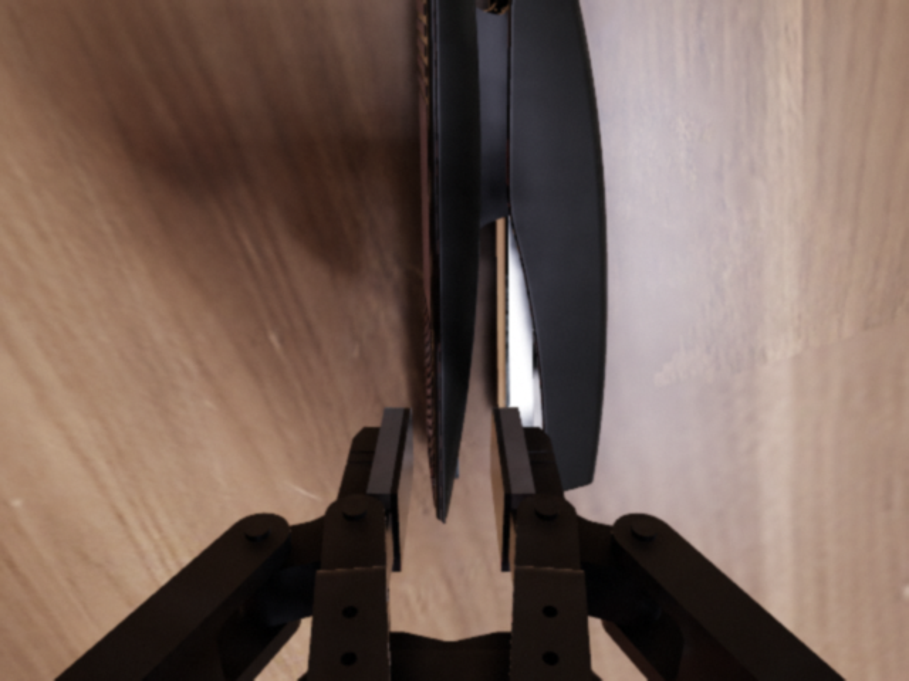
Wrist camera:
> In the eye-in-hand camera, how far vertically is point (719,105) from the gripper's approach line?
Measured in the wrist cam image, point (719,105)'s vertical distance from the end effector's aim line is 7.5 centimetres up.
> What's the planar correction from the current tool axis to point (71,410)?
To line the gripper up with point (71,410) in its own frame, it should move 13.1 centimetres left and 2.6 centimetres down.
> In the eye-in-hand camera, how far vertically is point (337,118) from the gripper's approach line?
Measured in the wrist cam image, point (337,118)'s vertical distance from the end effector's aim line is 7.2 centimetres up.
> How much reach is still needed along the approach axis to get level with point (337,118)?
Projected onto the approach axis, the distance from the fingertips to point (337,118) comes to 6.1 centimetres.
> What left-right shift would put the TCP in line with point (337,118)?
The off-center distance of point (337,118) from the gripper centerline is 3.3 centimetres left.
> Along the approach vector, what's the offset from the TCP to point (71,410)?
Along the tool axis, point (71,410) sits beyond the tool tip by 6.0 centimetres.
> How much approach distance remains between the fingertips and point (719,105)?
The approach-axis offset between the TCP and point (719,105) is 6.2 centimetres.
